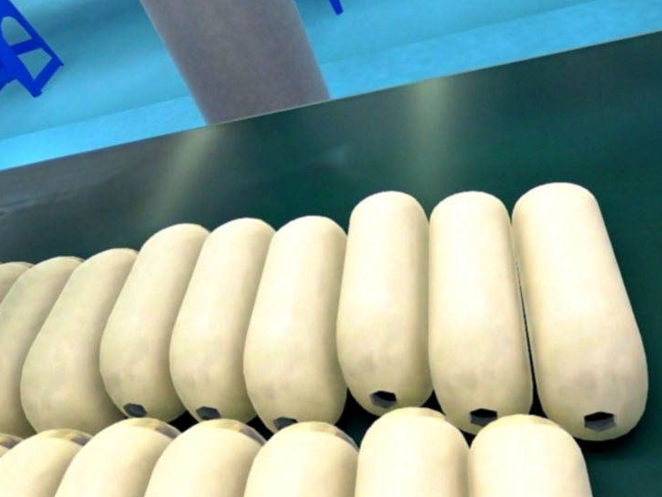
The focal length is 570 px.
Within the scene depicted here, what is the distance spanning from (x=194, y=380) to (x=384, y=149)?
173 millimetres

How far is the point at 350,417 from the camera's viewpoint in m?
0.210

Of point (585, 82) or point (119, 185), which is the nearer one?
point (585, 82)

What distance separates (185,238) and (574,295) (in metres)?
0.160

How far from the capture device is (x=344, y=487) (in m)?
0.161

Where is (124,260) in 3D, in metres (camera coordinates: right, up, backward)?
(-0.093, -0.005, -0.259)

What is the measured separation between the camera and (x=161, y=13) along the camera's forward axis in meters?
0.612

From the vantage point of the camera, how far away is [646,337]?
0.642 feet

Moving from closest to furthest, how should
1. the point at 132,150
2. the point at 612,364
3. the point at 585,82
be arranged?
the point at 612,364
the point at 585,82
the point at 132,150

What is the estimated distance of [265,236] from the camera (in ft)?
0.807

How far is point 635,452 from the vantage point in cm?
17.2

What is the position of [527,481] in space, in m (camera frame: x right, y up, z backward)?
(0.046, -0.055, -0.135)

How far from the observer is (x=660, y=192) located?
0.779 feet

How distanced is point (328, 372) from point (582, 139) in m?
0.173

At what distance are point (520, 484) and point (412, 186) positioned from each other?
0.584 ft

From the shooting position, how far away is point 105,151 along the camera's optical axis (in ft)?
1.405

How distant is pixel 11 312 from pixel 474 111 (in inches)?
9.85

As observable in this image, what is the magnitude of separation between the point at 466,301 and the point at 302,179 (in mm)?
168

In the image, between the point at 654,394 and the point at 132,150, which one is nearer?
the point at 654,394

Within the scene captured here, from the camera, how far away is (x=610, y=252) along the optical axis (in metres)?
0.180

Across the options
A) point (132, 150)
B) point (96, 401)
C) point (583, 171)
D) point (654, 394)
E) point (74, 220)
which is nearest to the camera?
point (654, 394)

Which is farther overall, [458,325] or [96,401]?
[96,401]

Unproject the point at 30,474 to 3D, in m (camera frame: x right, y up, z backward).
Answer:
(-0.097, -0.073, -0.186)
